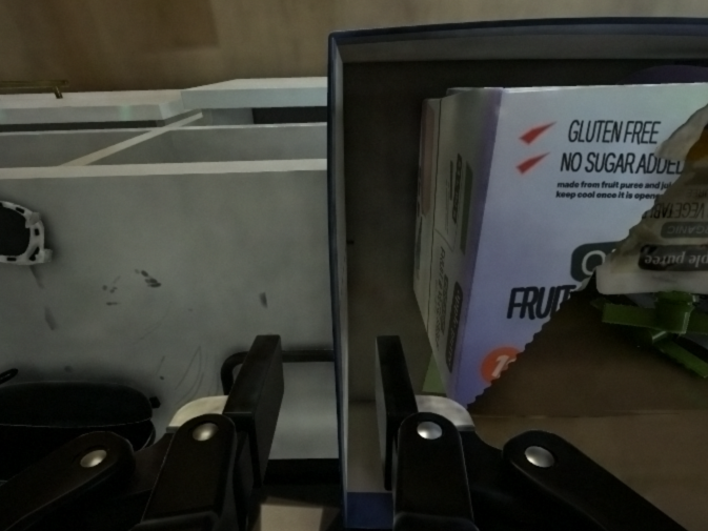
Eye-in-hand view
What's the difference between how far point <248, 306> is and how far point <448, 379> is from the camera (inches)? Along the optical axis, point <248, 306> lies beyond point <448, 379> by 5.4 inches.
What's the difference between how far point <362, 196> is and how far point <548, 150> is from the camera (inches)? Along the optical axis, point <362, 196> lies beyond point <548, 150> by 5.6 inches.
What's the difference between how far point <503, 298> is and how far point <239, 445> is from the camera (inches)? Along the optical axis, point <503, 298> lies beyond point <239, 445> by 2.7 inches.
